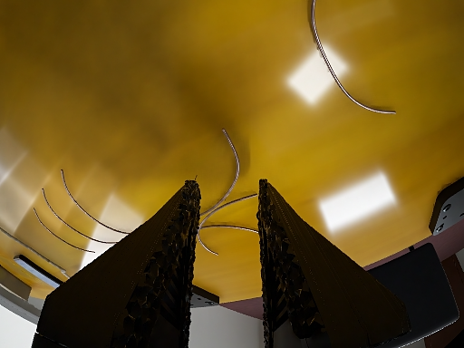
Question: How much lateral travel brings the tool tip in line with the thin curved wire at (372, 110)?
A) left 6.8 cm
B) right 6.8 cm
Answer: B

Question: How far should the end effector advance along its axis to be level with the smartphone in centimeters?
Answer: 1.3 cm.

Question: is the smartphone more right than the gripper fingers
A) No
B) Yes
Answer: A

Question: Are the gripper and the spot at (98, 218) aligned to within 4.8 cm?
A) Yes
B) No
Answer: B

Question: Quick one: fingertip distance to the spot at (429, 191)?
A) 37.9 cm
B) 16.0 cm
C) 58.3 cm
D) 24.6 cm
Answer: B

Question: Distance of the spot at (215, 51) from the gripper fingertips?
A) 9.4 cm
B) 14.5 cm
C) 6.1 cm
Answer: C

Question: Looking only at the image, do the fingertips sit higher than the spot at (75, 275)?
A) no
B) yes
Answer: B

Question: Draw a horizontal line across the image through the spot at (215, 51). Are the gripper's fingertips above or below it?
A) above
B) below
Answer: B

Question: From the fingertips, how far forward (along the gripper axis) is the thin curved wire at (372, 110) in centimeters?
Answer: 1.4 cm.

